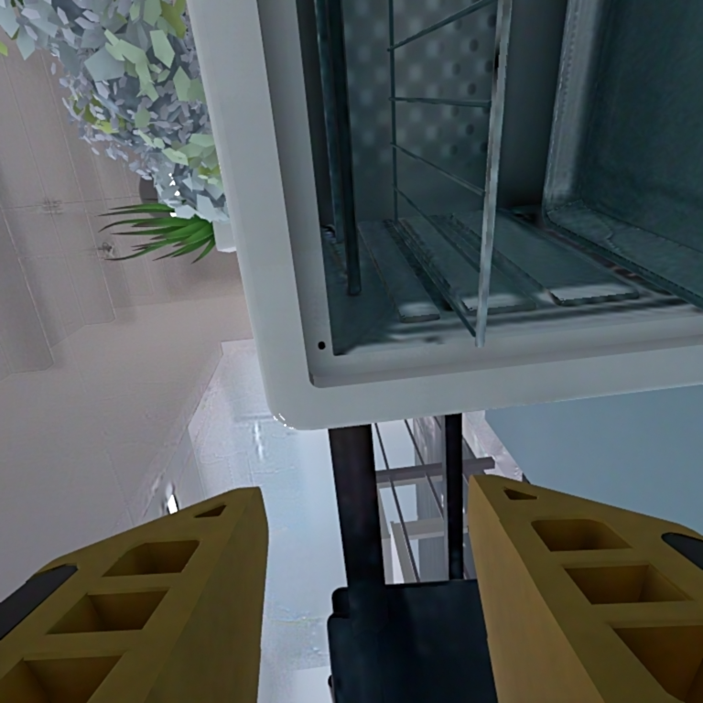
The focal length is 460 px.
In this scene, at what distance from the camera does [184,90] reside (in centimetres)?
17.2

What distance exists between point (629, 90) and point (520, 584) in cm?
28.1

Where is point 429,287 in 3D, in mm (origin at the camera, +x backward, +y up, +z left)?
(-250, 34, -42)

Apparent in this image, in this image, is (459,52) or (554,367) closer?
(554,367)

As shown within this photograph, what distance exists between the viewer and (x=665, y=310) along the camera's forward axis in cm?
20.7

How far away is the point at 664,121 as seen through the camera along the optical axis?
22.4 cm

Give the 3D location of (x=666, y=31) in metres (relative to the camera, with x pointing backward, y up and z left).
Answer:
(-0.217, 0.150, -0.148)

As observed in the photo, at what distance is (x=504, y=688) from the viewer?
0.236 ft

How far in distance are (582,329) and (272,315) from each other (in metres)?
0.13

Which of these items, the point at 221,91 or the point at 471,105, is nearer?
the point at 221,91

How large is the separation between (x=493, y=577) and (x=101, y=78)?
200mm

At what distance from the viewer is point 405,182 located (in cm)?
37.6

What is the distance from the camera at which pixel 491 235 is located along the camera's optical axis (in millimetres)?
163

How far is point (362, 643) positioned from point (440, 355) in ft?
3.40

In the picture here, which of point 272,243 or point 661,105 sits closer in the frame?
point 272,243

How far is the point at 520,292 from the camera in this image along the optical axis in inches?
8.90

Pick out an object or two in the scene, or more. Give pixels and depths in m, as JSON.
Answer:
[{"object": "oven wire rack", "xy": [482, 318], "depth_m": 0.179}, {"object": "green aloe plant", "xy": [187, 229], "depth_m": 0.337}]

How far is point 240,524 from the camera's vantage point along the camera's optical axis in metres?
0.08
